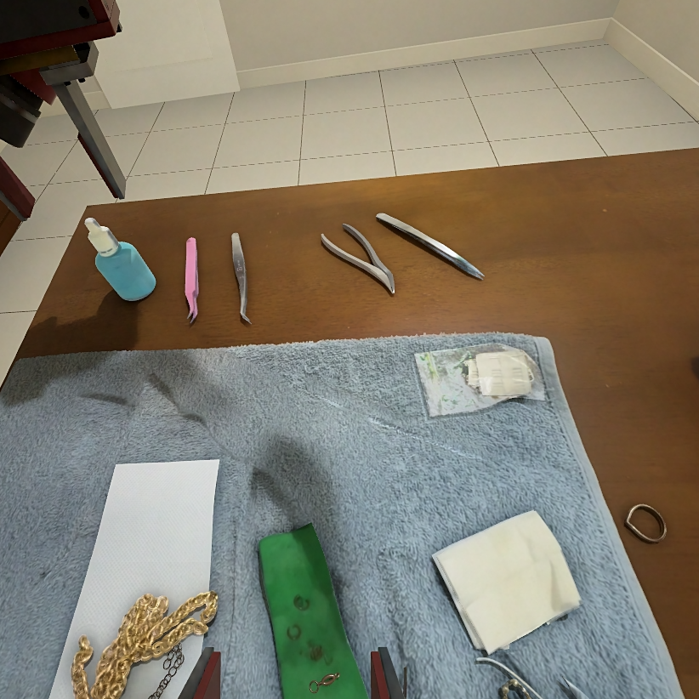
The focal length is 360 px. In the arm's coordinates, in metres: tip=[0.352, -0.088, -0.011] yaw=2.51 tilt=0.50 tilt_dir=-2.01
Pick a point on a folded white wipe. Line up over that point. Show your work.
Folded white wipe: pixel (495, 590)
Going straight down, the gripper lands at: (310, 662)
Error right in the image ≈ 0.093 m
Error up in the image ≈ 0.030 m
Image right, in the arm's axes = (cos(yaw), sin(yaw)) = (cos(2.51), sin(2.51)) = (-0.807, 0.590)
Image up, in the arm's axes = (-sin(yaw), cos(yaw)) = (-0.590, -0.807)
Move = error right × image right + error up × image up = 0.093 × (-0.807, 0.590) + 0.030 × (-0.590, -0.807) = (-0.093, 0.031) m
New position = tip + move = (0.352, -0.088) + (-0.093, 0.031) = (0.259, -0.057) m
Distance to move = √((-0.093)² + 0.031²) = 0.098 m
Lined up before the move (within 0.02 m)? 0.098 ≥ 0.02, so no
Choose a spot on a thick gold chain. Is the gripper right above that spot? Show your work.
Thick gold chain: pixel (131, 638)
Going straight down, the gripper lands at: (310, 662)
Error right in the image ≈ -0.091 m
Error up in the image ≈ 0.009 m
Image right, in the arm's axes = (cos(yaw), sin(yaw)) = (cos(2.51), sin(2.51)) = (-0.807, 0.590)
Image up, in the arm's axes = (-sin(yaw), cos(yaw)) = (-0.590, -0.807)
Move = error right × image right + error up × image up = -0.091 × (-0.807, 0.590) + 0.009 × (-0.590, -0.807) = (0.068, -0.061) m
New position = tip + move = (0.352, -0.088) + (0.068, -0.061) = (0.420, -0.149) m
Distance to move = √(0.068² + (-0.061)²) = 0.091 m
Lined up (within 0.02 m)? 0.091 ≥ 0.02, so no
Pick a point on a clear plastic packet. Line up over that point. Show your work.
Clear plastic packet: pixel (480, 364)
Going straight down, the gripper lands at: (310, 662)
Error right in the image ≈ 0.113 m
Error up in the image ≈ 0.159 m
Image right, in the arm's axes = (cos(yaw), sin(yaw)) = (cos(2.51), sin(2.51)) = (-0.807, 0.590)
Image up, in the arm's axes = (-sin(yaw), cos(yaw)) = (-0.590, -0.807)
Move = error right × image right + error up × image up = 0.113 × (-0.807, 0.590) + 0.159 × (-0.590, -0.807) = (-0.185, -0.062) m
New position = tip + move = (0.352, -0.088) + (-0.185, -0.062) = (0.167, -0.150) m
Distance to move = √((-0.185)² + (-0.062)²) = 0.195 m
Lined up before the move (within 0.02 m)? 0.195 ≥ 0.02, so no
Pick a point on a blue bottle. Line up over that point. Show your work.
Blue bottle: pixel (127, 284)
Going straight down, the gripper lands at: (310, 662)
Error right in the image ≈ -0.164 m
Error up in the image ≈ 0.258 m
Image right, in the arm's axes = (cos(yaw), sin(yaw)) = (cos(2.51), sin(2.51)) = (-0.807, 0.590)
Image up, in the arm's axes = (-sin(yaw), cos(yaw)) = (-0.590, -0.807)
Move = error right × image right + error up × image up = -0.164 × (-0.807, 0.590) + 0.258 × (-0.590, -0.807) = (-0.020, -0.305) m
New position = tip + move = (0.352, -0.088) + (-0.020, -0.305) = (0.332, -0.393) m
Distance to move = √((-0.020)² + (-0.305)²) = 0.306 m
Lined up before the move (within 0.02 m)? 0.306 ≥ 0.02, so no
